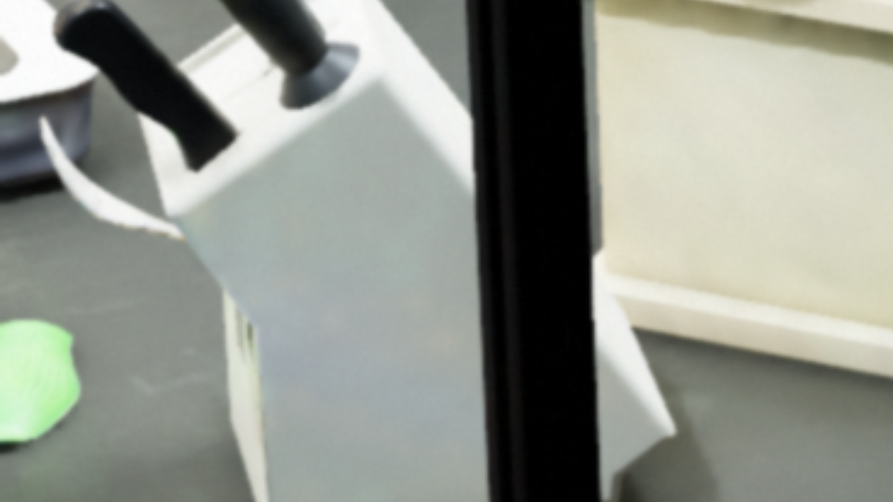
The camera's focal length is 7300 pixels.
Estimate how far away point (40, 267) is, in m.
2.02
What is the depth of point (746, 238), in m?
1.96
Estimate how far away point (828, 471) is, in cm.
190.3
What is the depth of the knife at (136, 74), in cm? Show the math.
Actual size ~ 5.5 cm
Edges: (65, 3), (217, 155)
Apparent size = sqrt((217 - 65)**2 + (155 - 3)**2) = 215 px
Distance from the camera = focal length * actual size / apparent size = 7300 * 5.5 / 215 = 186.7 cm
